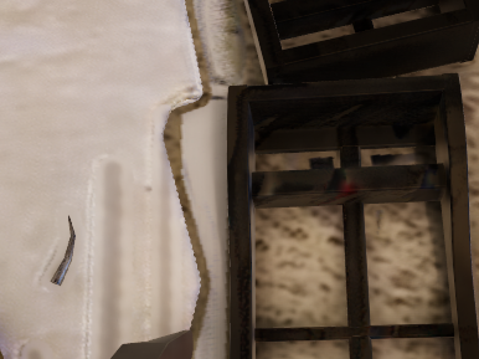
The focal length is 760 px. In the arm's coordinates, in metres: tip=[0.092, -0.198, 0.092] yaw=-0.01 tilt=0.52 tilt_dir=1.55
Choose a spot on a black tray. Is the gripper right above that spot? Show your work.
Black tray: at (400, 108)
Spot straight below the gripper: (356, 343)
Offset right in the picture ~ 0.020 m
Offset up in the picture ~ 0.086 m
Picture right, in the arm's axes = (cos(yaw), sin(yaw)) = (cos(-0.01), sin(-0.01)) = (1.000, -0.010)
Picture up, in the arm's axes = (-sin(yaw), cos(yaw)) = (0.010, 1.000)
Move = offset right * picture right + offset up * picture up = 0.020 * (1.000, -0.010) + 0.086 * (0.010, 1.000) = (0.021, 0.086) m
Goal = tip + move = (0.092, -0.198) + (0.021, 0.086) = (0.113, -0.112) m
Length of the move = sqrt(0.021**2 + 0.086**2) = 0.089 m
Lined up (within 0.02 m)? 0.089 >= 0.02, so no
